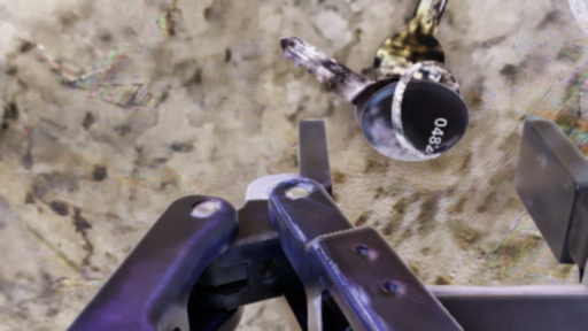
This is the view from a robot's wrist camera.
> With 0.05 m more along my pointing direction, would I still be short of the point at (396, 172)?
No.
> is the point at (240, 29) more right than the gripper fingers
No.
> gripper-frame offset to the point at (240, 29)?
Left: 0.050 m, up: 0.028 m, forward: 0.017 m.
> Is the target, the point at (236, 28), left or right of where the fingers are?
left
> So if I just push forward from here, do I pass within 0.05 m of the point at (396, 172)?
Yes.
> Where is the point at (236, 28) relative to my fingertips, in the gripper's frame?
Left: 0.051 m, up: 0.029 m, forward: 0.016 m.
